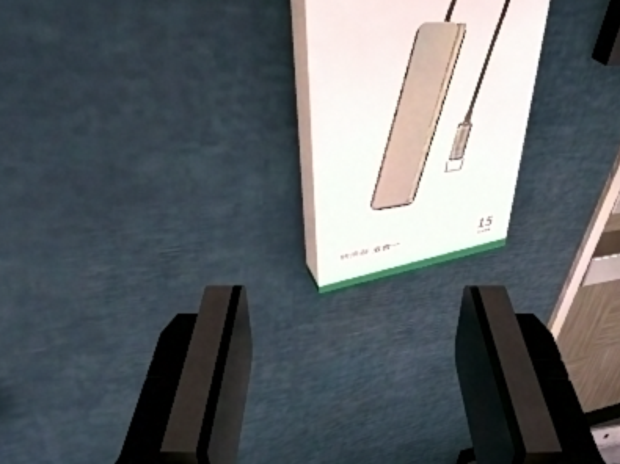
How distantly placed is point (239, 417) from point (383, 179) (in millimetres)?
194

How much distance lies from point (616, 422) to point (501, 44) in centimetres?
42.0

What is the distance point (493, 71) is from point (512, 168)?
0.059 meters

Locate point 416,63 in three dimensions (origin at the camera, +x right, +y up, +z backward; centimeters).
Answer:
(4.6, 7.2, -26.2)

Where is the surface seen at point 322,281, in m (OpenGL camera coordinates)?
(0.007, -0.025, -0.317)

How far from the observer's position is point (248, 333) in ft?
0.404

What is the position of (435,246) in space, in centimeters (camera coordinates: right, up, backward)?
(6.8, -0.8, -32.9)

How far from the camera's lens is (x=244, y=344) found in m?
0.118

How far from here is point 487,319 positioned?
10.5 cm

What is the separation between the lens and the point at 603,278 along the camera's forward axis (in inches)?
19.47

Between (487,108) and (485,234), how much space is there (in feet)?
0.255

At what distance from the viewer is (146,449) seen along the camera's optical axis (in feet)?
0.303

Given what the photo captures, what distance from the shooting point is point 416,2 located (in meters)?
0.246

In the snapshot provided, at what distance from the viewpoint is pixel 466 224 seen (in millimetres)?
328

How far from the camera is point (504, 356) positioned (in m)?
0.099

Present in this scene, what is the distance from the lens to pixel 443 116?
28.2 centimetres

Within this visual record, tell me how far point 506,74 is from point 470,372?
0.204 m
